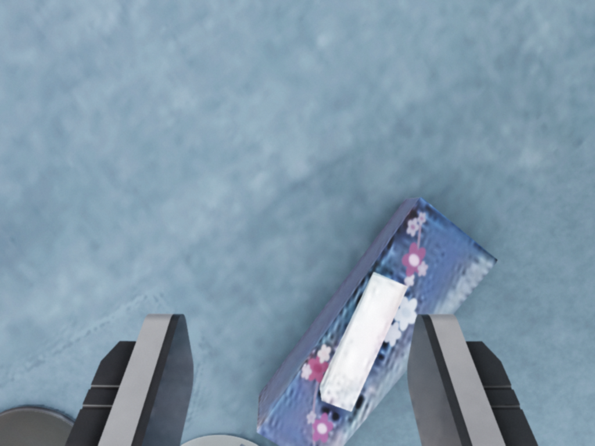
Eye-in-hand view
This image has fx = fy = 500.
From where this photo was taken, how far away is the point at (432,307) (millimetres)? Just the number.
Answer:
272
How far apart sideways are the gripper tips and the point at (459,298), and in what direction (millimetres)?
Answer:
87 to the right
how far ahead of the gripper tips is the point at (459,298) along its axis
(in millimetres) Just the number.
Answer:
131
Align with the point at (432,307): left or right?
Answer:
right
